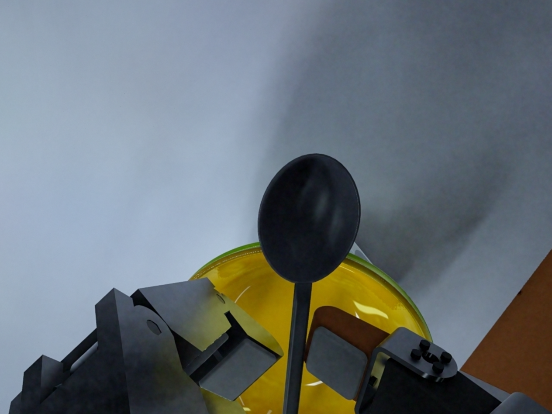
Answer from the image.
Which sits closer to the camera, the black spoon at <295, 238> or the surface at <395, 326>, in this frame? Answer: the black spoon at <295, 238>
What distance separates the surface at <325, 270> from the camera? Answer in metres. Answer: 0.178 m
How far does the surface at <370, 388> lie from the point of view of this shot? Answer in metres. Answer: 0.176 m
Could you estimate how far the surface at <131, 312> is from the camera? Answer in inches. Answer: 4.1 in
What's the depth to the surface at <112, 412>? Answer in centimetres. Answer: 8.0 cm
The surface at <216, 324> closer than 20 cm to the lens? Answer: yes
